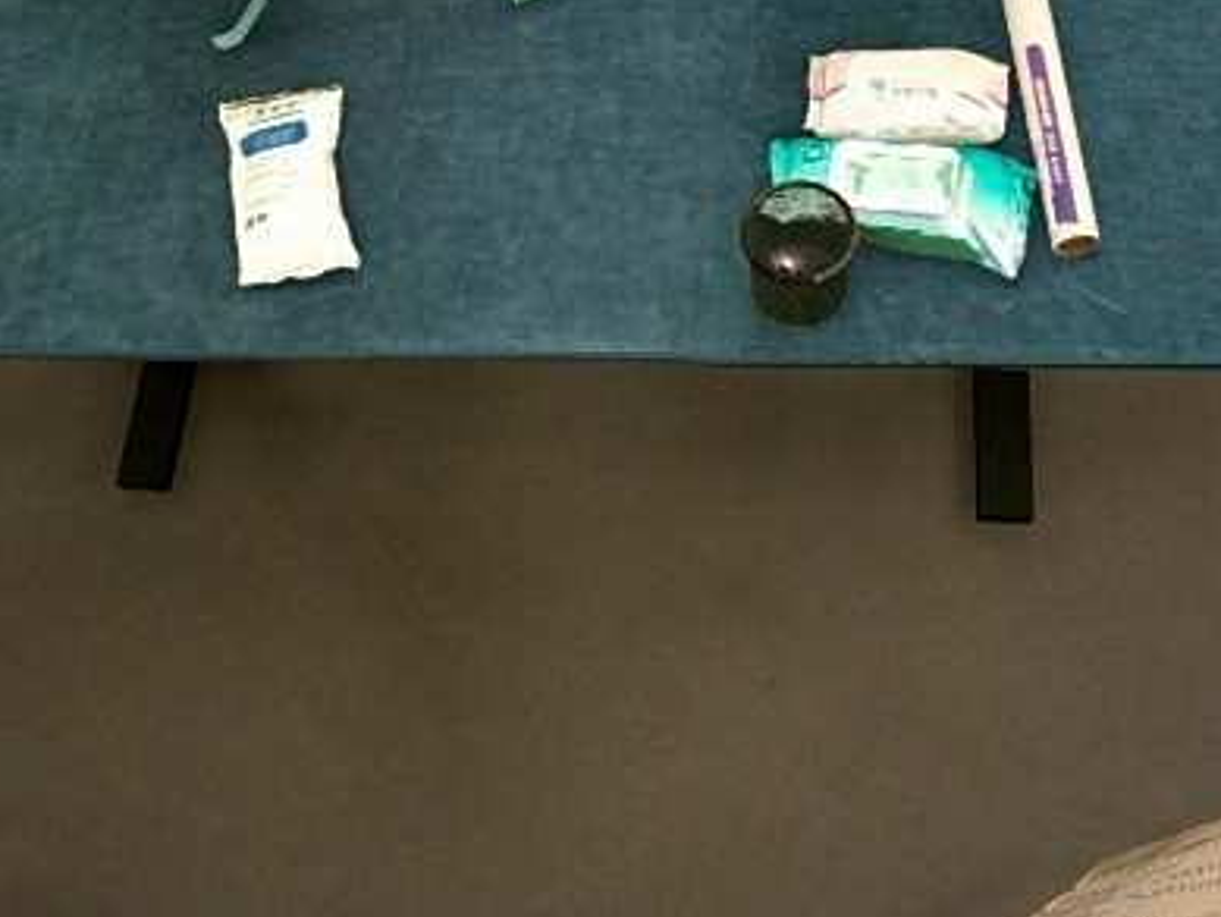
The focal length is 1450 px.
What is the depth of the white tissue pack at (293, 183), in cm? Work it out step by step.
True size ≈ 9.4 cm
Edges: (232, 191), (335, 179)
Size in the image = √((335 − 232)² + (191 − 179)²) = 104 px
Distance = focal length × true size ÷ size in the image = 1450 × 9.4 ÷ 104 = 131.1 cm
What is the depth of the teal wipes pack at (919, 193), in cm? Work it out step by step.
True size ≈ 22.1 cm
Edges: (769, 156), (1026, 220)
Size in the image = √((1026 − 769)² + (220 − 156)²) = 265 px
Distance = focal length × true size ÷ size in the image = 1450 × 22.1 ÷ 265 = 120.9 cm
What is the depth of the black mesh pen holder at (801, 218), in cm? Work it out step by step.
True size ≈ 12.5 cm
Edges: (800, 179), (800, 329)
Size in the image = 329 − 179 = 150 px
Distance = focal length × true size ÷ size in the image = 1450 × 12.5 ÷ 150 = 120.8 cm
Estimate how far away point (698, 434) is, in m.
1.956
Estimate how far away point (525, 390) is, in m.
2.012
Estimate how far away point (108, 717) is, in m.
1.890
